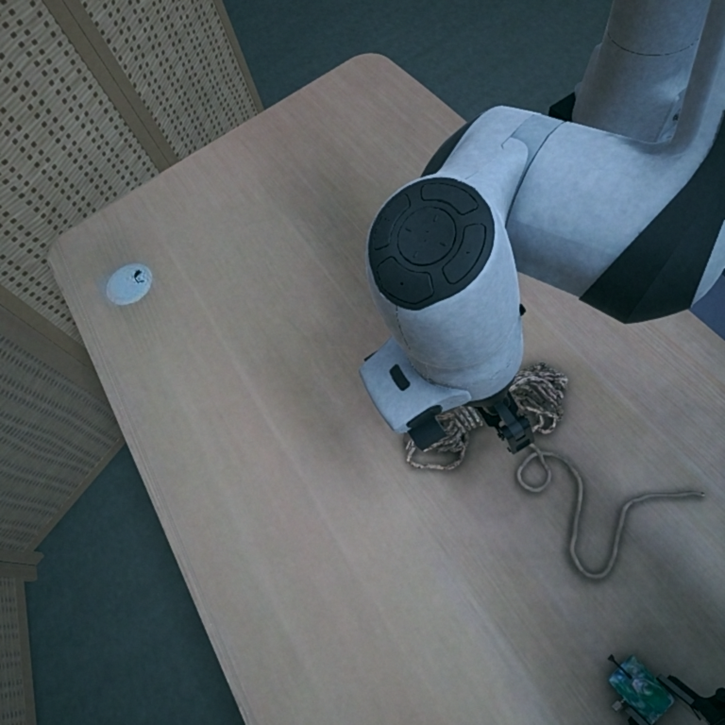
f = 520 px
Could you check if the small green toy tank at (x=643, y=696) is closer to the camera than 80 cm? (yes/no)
yes
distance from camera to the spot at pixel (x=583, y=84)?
75.1 cm
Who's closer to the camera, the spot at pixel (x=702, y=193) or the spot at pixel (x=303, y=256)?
the spot at pixel (x=702, y=193)
